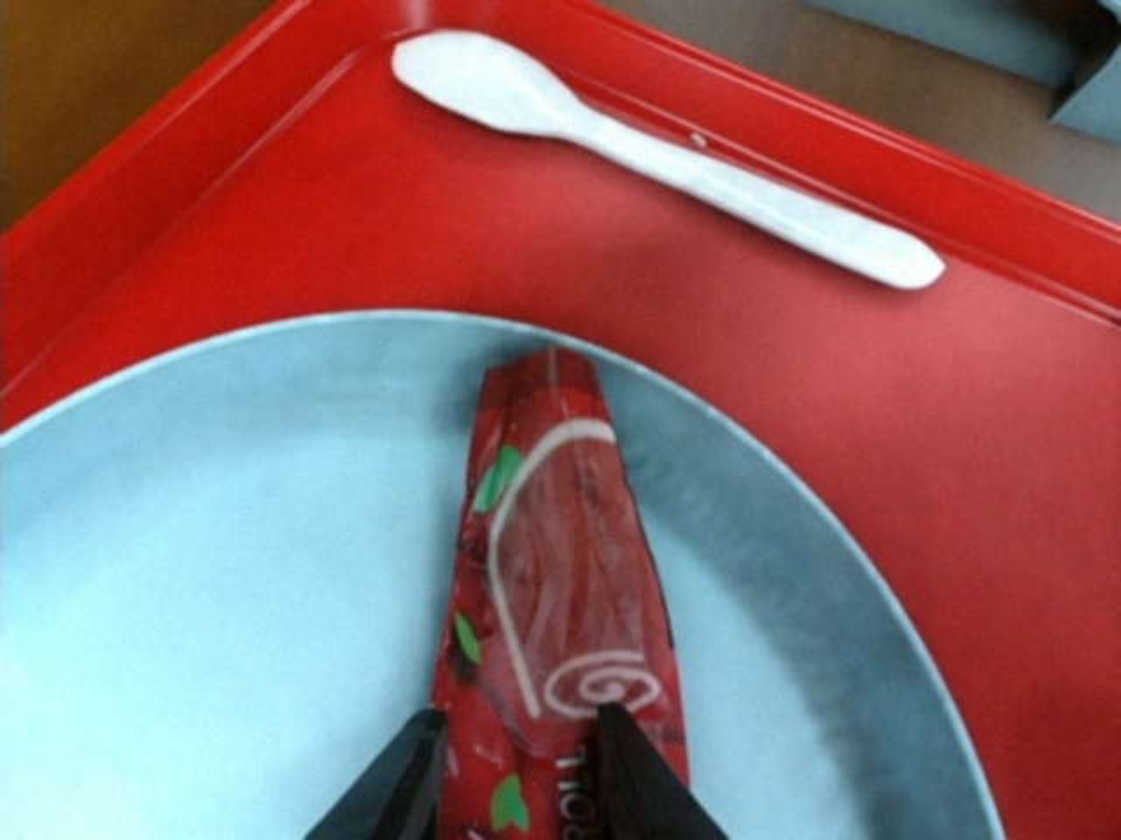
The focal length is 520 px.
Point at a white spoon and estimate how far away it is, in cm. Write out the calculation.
Pixel: (442, 76)
Opposite edges: (399, 43), (942, 269)
Size in the image = sqrt((942 - 399)^2 + (269 - 43)^2) = 588 px
Actual size ≈ 15.7 cm
Depth = focal length * actual size / size in the image = 520 * 15.7 / 588 = 13.9 cm
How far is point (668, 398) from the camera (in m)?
0.099
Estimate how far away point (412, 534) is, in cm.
10.5
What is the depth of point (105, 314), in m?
0.120
